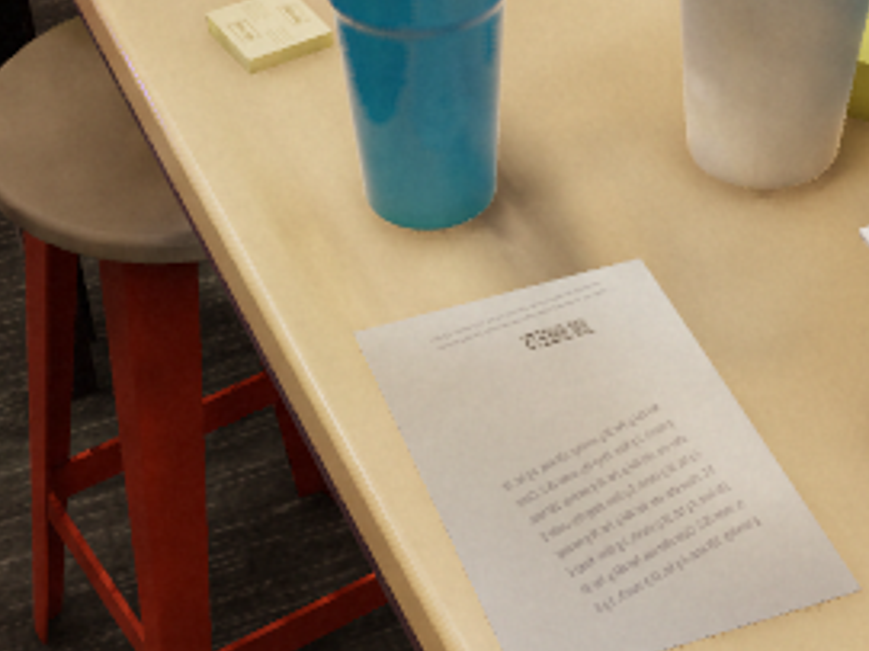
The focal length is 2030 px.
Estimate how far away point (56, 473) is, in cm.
194.4
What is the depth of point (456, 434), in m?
0.858
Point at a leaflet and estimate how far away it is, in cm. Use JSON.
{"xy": [594, 444], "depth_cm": 84.9}
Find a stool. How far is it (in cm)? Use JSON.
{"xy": [68, 152], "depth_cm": 156.3}
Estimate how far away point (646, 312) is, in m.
0.912
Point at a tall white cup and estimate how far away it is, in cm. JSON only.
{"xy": [735, 94], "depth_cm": 94.1}
